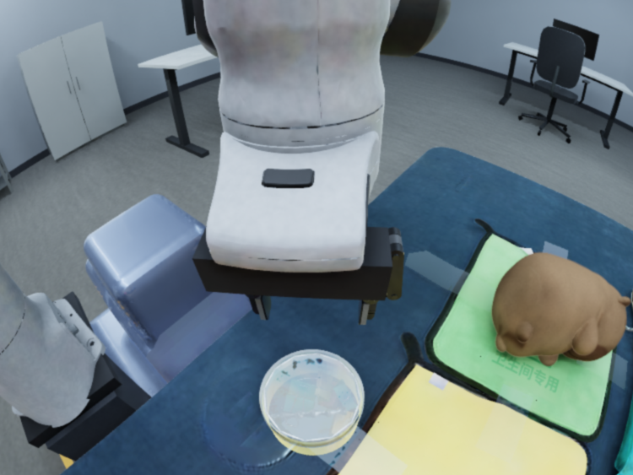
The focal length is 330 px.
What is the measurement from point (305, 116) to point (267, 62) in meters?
0.028

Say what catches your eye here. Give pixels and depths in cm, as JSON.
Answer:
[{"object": "brown plush toy", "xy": [559, 304], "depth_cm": 28.6}]

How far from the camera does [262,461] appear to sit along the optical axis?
29.5 cm

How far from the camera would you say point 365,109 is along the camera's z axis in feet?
0.454

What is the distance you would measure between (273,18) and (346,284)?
0.380 feet

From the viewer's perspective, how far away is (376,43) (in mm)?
126

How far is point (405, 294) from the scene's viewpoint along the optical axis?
0.460 metres

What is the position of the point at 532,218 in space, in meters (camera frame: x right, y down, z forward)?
(0.446, -0.038, 0.581)

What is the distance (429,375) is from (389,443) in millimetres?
100

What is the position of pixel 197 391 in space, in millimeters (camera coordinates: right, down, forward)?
(-145, 189, 354)

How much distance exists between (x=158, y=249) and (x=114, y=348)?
0.495 meters

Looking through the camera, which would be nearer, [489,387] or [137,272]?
[489,387]

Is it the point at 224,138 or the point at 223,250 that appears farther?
the point at 224,138

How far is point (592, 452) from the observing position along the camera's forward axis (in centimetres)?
24.6

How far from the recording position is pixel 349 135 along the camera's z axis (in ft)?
0.465

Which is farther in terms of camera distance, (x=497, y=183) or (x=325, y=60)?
(x=497, y=183)

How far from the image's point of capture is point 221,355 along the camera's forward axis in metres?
0.393

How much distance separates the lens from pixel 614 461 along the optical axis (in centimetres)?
22.6
